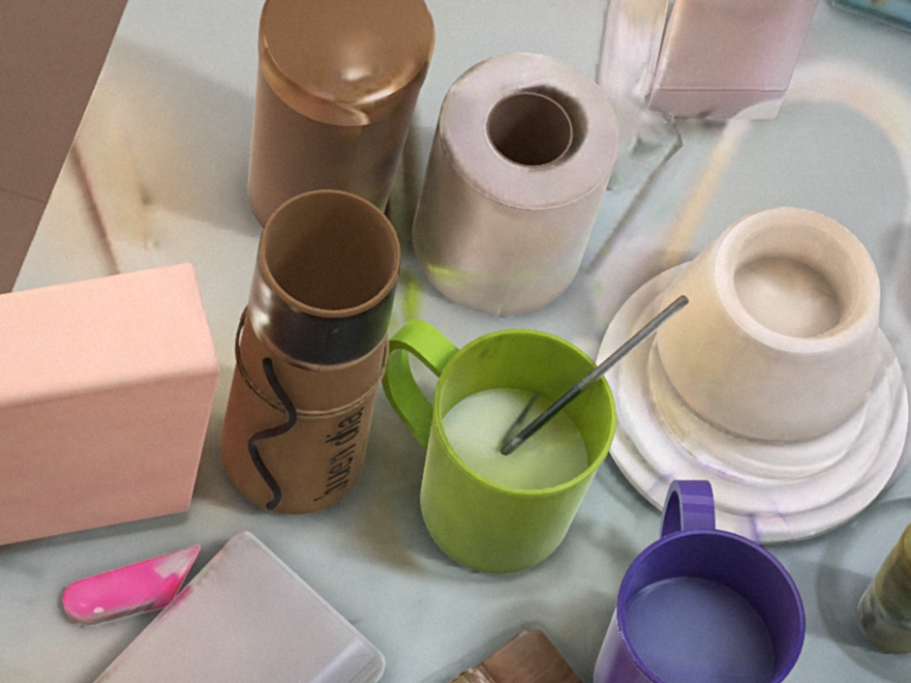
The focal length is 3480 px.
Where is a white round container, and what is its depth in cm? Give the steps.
Location: (774, 366)
Opposite edges: (762, 441), (773, 207)
Apparent span = √((773 - 762)² + (441 - 207)²) = 234 px
True span ≈ 11.3 cm
Distance from the camera = focal length × true span / apparent span = 3480 × 11.3 / 234 = 168.1 cm
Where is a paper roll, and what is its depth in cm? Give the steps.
Location: (517, 111)
Opposite edges: (429, 155), (598, 212)
Apparent span = √((598 - 429)² + (212 - 155)²) = 178 px
True span ≈ 8.5 cm
Distance from the camera = focal length × true span / apparent span = 3480 × 8.5 / 178 = 166.2 cm
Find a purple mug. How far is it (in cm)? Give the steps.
Location: (693, 638)
Opposite edges: (619, 588), (797, 588)
Apparent span = 797 - 619 = 178 px
True span ≈ 8.1 cm
Distance from the camera = focal length × true span / apparent span = 3480 × 8.1 / 178 = 158.4 cm
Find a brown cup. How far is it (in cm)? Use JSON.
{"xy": [339, 309], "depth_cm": 160.6}
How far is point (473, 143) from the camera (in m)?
1.64
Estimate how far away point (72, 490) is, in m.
1.60
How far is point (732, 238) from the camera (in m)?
1.65
